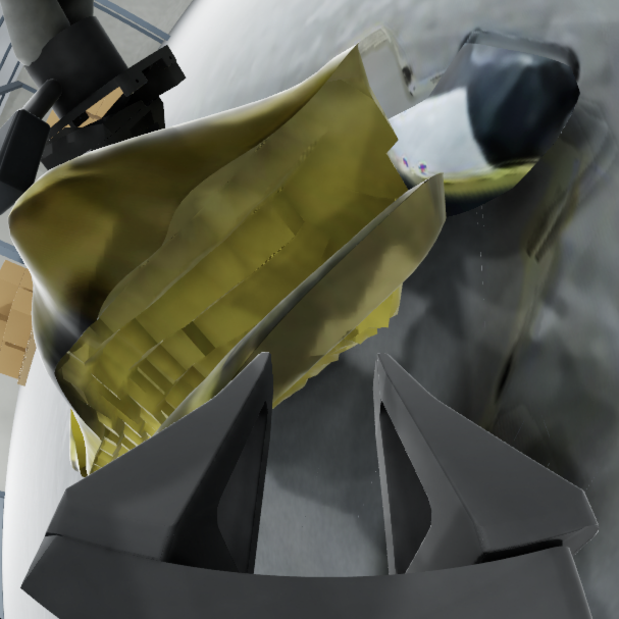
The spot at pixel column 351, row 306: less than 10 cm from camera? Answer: No
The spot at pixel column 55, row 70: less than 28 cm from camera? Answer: Yes
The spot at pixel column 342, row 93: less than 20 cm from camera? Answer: Yes
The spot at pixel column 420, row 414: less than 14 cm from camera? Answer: Yes
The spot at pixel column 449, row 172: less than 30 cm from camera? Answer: Yes
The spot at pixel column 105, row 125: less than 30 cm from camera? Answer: Yes
